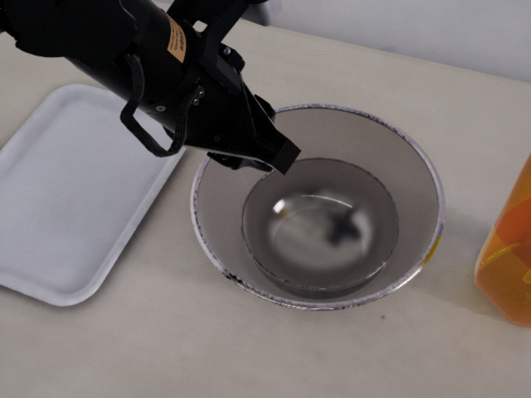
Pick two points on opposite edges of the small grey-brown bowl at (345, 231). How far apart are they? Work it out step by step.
Actual span ≈ 13.8 cm
Edge pixels: (249, 257), (393, 198)
Span in pixels = sqrt((393 - 249)^2 + (257 - 198)^2) = 156 px
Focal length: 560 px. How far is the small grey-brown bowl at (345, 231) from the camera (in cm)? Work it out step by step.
Distance from the camera = focal length * actual span / span in pixels = 560 * 13.8 / 156 = 49.5 cm
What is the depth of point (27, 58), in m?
0.732
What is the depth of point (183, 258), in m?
0.540
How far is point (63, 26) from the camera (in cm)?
26.6
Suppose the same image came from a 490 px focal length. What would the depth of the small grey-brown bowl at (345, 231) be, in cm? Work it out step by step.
Distance from the camera = focal length * actual span / span in pixels = 490 * 13.8 / 156 = 43.3 cm
